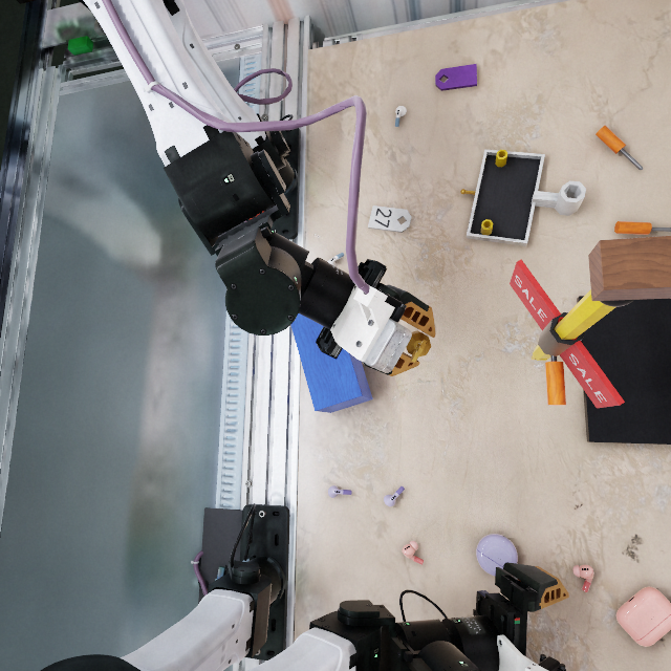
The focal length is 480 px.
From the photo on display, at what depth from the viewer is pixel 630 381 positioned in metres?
0.604

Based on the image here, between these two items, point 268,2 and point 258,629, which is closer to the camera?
point 258,629

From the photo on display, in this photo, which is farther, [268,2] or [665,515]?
[268,2]

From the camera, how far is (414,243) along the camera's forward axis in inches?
28.49

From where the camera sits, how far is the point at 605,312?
302mm

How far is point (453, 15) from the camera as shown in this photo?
828mm

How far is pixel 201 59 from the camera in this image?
52.5 centimetres

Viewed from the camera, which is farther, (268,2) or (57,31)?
(57,31)

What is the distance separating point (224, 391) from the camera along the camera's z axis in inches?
29.80

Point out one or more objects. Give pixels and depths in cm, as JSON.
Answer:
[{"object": "purple tag", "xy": [458, 79], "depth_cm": 75.0}, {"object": "pink charging case", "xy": [639, 615], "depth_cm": 55.2}, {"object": "red sale sign", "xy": [587, 379], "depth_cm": 41.0}, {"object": "white-framed black tray", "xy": [499, 222], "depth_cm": 69.3}]

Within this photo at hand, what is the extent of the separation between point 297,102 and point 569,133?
0.440m

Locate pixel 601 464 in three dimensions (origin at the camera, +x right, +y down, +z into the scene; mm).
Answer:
(338, 164, 609)

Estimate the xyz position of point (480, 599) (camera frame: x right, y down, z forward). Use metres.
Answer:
(0.163, 0.297, 0.540)

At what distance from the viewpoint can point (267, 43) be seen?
87.2cm

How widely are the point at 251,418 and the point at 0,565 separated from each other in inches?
19.66

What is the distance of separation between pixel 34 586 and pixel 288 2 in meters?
1.064

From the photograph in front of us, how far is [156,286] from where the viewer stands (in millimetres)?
824

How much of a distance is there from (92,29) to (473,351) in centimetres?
99.2
